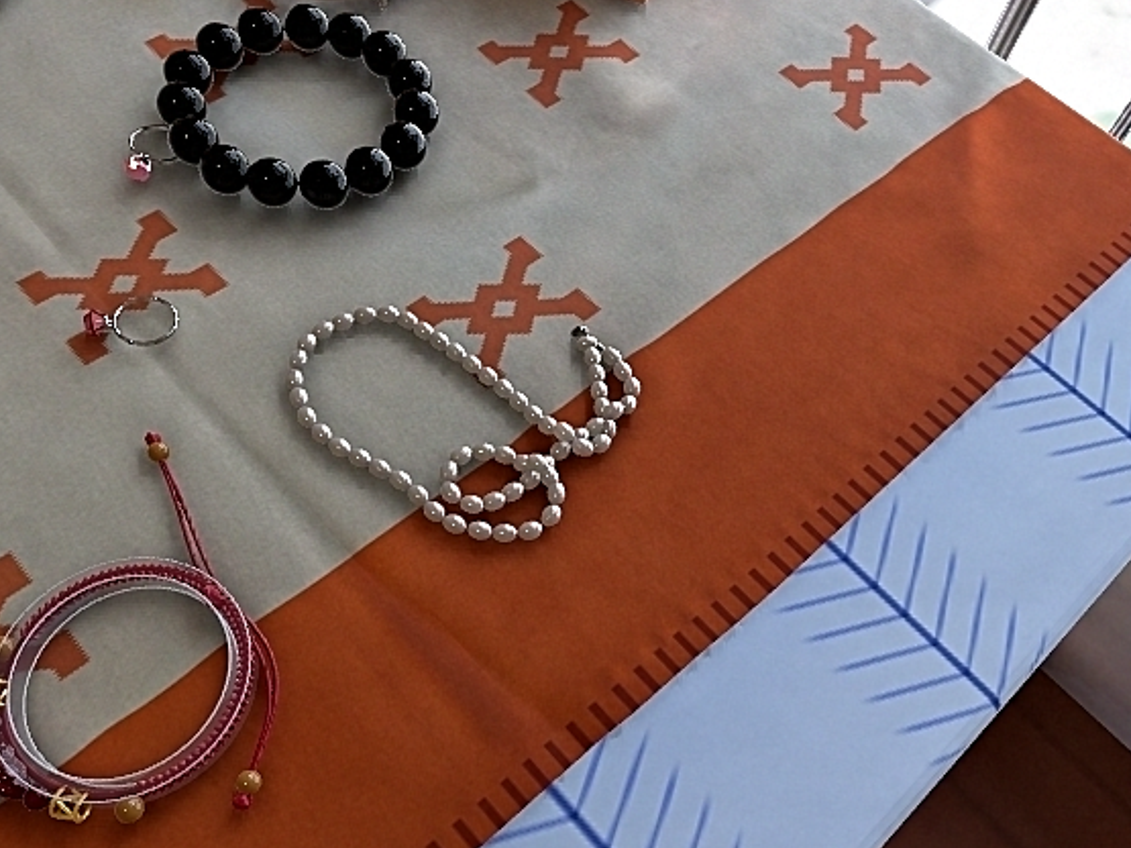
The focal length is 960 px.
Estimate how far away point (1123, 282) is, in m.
0.338
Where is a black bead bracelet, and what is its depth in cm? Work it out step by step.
Pixel: (406, 74)
Edge pixels: (156, 107), (437, 107)
Size in pixels = 437 − 156 = 281 px
Physical size ≈ 9.0 cm
Depth = focal length × physical size ÷ size in pixels = 960 × 9.0 ÷ 281 = 30.7 cm
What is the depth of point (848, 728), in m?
0.254
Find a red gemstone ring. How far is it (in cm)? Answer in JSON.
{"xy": [100, 327], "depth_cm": 28.1}
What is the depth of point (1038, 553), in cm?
28.4
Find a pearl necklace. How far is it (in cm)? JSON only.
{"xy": [579, 441], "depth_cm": 27.8}
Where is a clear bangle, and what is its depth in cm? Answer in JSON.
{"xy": [21, 647], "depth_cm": 23.2}
